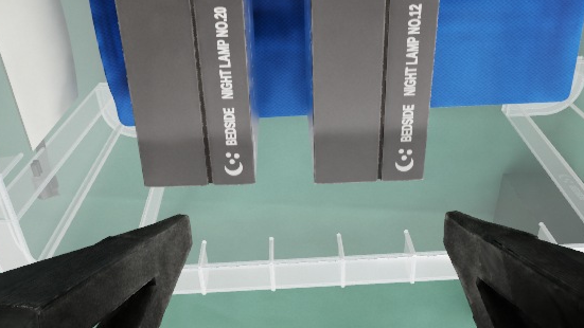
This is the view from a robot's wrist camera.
Prompt: distance from camera to the dark grey box seen at (145, 24)? Use centimeters. No need to be exact.
Response: 23 centimeters.

Prompt: distance from camera to pixel (394, 290)? Use centimeters. No need to be exact.
Response: 46 centimeters.

Prompt: distance from camera to pixel (0, 34)? Use centimeters. No need to be exact.
Response: 21 centimeters.

Prompt: Operator check: the dark grey box seen at (145, 24) left or right of TCP?
Response: Left.

